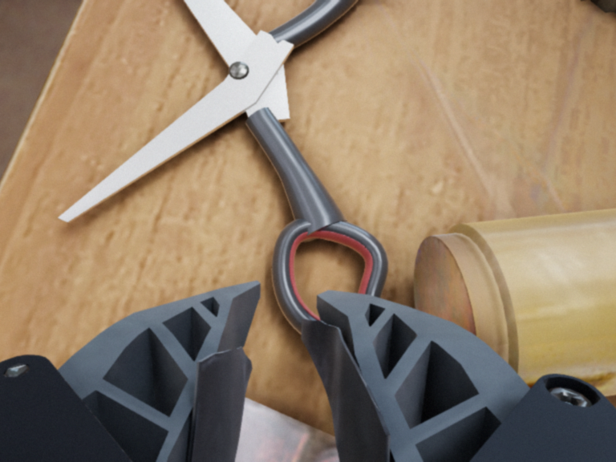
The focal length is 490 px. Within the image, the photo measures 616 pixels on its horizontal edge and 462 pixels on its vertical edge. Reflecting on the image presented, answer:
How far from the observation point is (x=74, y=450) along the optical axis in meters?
0.05

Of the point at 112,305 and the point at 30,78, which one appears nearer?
the point at 112,305

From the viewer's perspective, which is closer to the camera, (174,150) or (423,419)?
(423,419)

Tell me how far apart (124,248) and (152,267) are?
0.01 metres

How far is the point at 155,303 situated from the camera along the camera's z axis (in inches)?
5.58

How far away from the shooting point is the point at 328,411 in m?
0.14

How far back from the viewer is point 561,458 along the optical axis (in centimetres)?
5.0

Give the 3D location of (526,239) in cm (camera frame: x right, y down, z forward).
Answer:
(4.8, 0.2, 10.9)

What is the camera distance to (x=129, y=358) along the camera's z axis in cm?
7.8

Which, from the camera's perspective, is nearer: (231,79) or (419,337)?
(419,337)

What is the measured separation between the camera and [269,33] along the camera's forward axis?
0.16 metres

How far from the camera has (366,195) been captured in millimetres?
155

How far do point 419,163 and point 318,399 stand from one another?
3.13 inches

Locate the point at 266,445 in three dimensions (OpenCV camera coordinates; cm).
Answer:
(-1.1, 5.6, 12.8)

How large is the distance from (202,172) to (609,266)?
4.38 inches

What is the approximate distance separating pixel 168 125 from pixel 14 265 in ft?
0.21

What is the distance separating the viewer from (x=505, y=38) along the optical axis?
0.569ft
